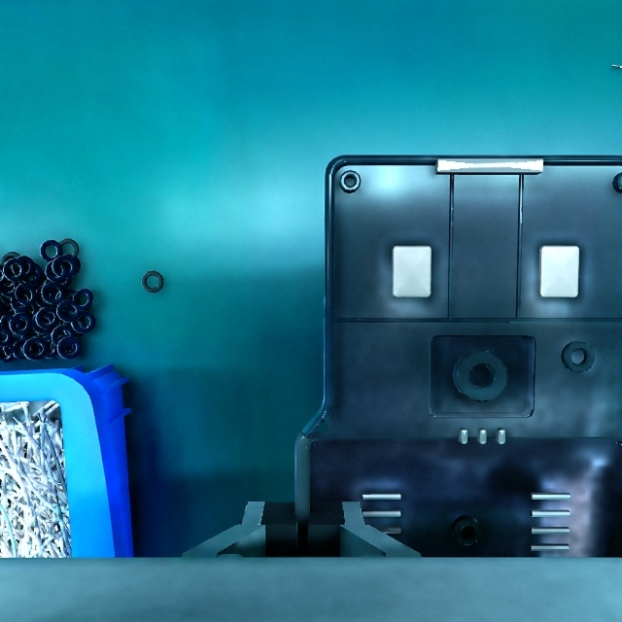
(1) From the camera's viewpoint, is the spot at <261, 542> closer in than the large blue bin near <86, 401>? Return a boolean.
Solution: true
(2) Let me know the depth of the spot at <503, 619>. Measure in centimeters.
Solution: 8.7 cm
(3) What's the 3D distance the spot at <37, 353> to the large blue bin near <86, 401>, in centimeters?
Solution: 8.5 cm
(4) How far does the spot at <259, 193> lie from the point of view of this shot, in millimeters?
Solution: 278 mm
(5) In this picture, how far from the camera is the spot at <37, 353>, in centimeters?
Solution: 27.8 cm
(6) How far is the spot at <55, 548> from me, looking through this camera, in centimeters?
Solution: 25.9 cm
